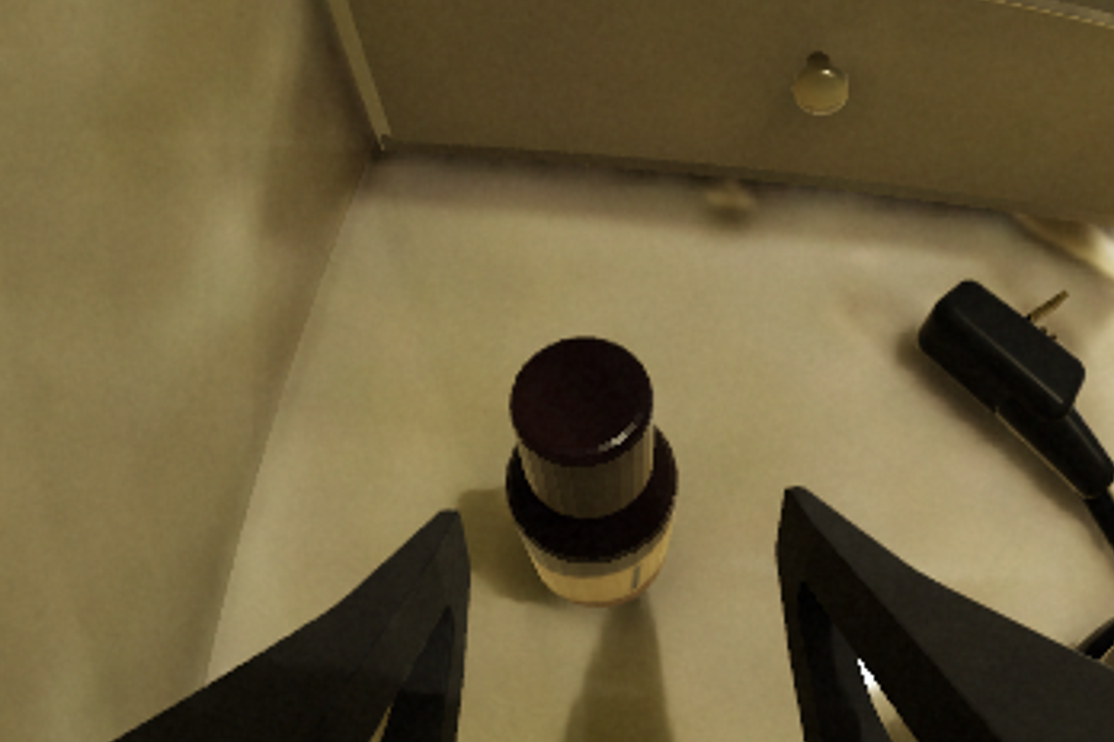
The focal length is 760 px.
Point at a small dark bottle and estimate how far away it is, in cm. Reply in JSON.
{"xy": [593, 548], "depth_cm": 12.5}
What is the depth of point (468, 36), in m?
0.188
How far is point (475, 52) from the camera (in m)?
0.193
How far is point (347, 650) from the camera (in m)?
0.065
